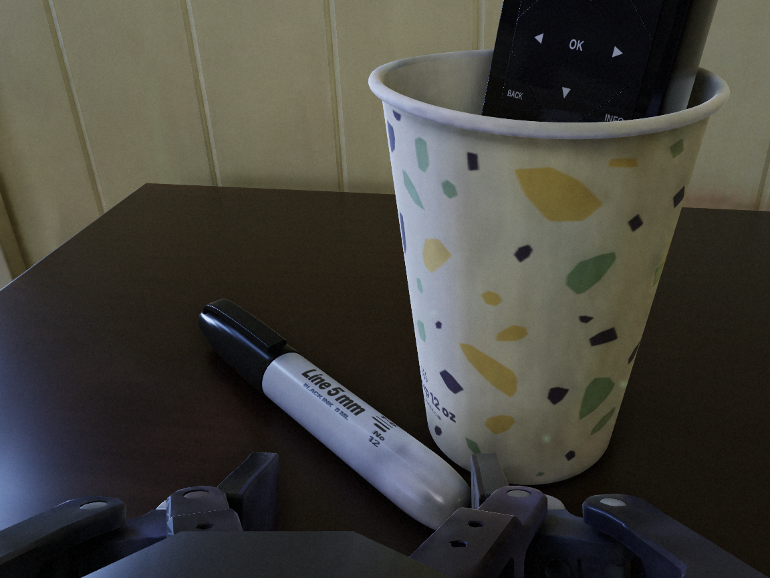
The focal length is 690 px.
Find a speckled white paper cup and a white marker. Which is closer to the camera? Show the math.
Speckled white paper cup: pixel (515, 340), depth ≈ 17.3 cm
White marker: pixel (314, 410), depth ≈ 21.1 cm
Comparison: 17.3 < 21.1
Answer: speckled white paper cup
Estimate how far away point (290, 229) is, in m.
0.363
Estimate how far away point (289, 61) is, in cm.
40.0
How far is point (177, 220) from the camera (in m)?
0.373
